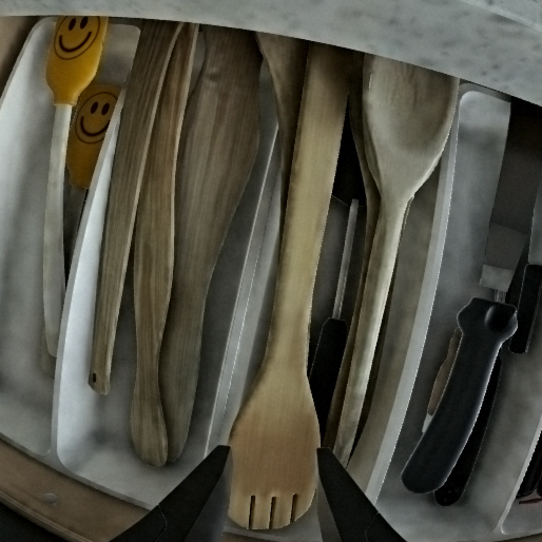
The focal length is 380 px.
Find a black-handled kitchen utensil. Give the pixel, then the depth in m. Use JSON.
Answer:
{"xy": [477, 326], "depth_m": 0.181}

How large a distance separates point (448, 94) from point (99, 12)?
159 millimetres

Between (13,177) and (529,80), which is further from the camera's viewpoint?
(13,177)

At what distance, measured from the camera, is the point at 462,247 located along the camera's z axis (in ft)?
0.716

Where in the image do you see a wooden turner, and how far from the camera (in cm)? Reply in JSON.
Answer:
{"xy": [147, 57], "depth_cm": 17.3}

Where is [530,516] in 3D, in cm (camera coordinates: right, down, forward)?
(18.0, 19.4, 19.2)

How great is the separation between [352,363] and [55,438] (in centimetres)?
18.0

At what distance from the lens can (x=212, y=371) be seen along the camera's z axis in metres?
0.227

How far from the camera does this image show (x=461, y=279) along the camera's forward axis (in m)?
0.219

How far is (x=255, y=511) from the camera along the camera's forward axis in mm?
182

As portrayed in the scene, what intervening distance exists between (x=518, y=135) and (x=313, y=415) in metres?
0.192

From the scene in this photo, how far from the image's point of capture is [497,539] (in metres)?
0.179

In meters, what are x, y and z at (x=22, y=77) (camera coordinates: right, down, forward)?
(-0.175, -0.121, 0.194)

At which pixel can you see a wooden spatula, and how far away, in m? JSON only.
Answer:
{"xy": [282, 468], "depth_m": 0.186}

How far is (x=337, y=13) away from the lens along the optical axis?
0.086 m

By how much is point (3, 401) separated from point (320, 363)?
0.231 meters

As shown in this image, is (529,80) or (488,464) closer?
(529,80)

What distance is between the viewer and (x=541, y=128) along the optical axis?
0.551 feet

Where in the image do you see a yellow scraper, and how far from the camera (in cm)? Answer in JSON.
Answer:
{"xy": [66, 76], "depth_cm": 18.4}

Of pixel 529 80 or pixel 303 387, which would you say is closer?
pixel 529 80

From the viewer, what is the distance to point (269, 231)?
0.193 m
